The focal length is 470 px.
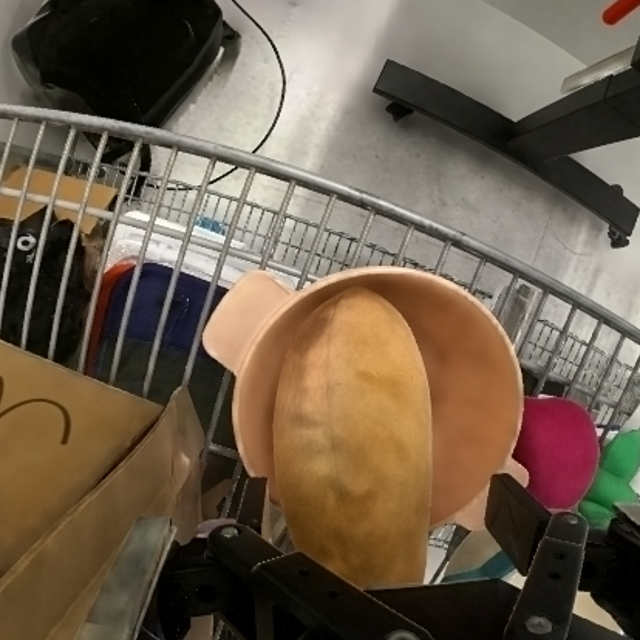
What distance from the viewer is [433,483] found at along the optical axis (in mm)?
212

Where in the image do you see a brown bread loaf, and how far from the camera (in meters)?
(347, 425), 0.158 meters

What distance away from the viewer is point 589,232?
943 millimetres

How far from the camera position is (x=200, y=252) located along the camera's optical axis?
62.0 cm

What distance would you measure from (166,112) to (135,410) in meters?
0.783

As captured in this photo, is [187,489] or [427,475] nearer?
[427,475]

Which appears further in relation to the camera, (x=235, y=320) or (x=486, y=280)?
(x=486, y=280)

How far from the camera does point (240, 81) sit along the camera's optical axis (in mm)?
885

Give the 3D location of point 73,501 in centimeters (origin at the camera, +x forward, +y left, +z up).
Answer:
(12.7, 8.0, -5.5)

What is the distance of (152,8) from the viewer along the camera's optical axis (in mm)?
615

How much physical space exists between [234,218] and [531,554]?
18.7 cm

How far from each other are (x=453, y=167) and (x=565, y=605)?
96.1cm

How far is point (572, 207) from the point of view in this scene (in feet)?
3.063

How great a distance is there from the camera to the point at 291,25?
865 millimetres

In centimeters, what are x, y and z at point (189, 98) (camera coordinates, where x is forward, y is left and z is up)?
(88.8, 26.7, 47.7)

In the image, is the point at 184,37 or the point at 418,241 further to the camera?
the point at 418,241

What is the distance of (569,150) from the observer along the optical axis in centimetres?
68.9

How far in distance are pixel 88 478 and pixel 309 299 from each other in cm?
11.5
